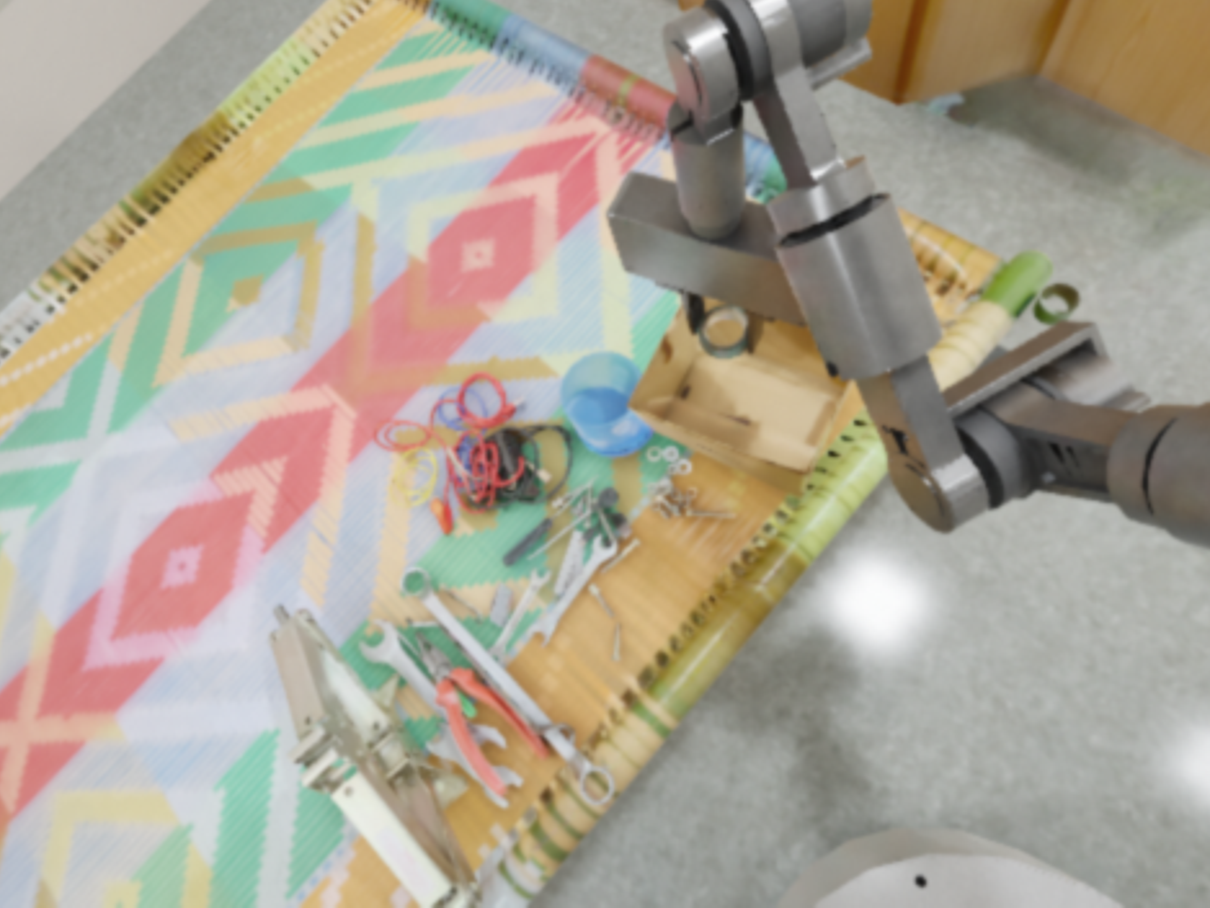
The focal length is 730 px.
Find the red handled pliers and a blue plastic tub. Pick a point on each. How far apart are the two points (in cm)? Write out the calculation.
Red handled pliers: pixel (442, 669), depth ~ 80.0 cm
Blue plastic tub: pixel (592, 390), depth ~ 80.8 cm
Gap across the image ~ 34.5 cm
Depth gap = 80.8 - 80.0 = 0.8 cm
Distance = sqrt(gap across the image**2 + depth gap**2) = sqrt(34.5**2 + 0.8**2) = 34.5 cm
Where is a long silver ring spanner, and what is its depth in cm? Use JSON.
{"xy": [488, 664], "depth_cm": 78.4}
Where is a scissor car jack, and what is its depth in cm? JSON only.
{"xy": [398, 775], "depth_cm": 78.9}
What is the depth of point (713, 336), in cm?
83.7
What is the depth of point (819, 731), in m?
1.102
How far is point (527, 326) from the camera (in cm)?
94.9
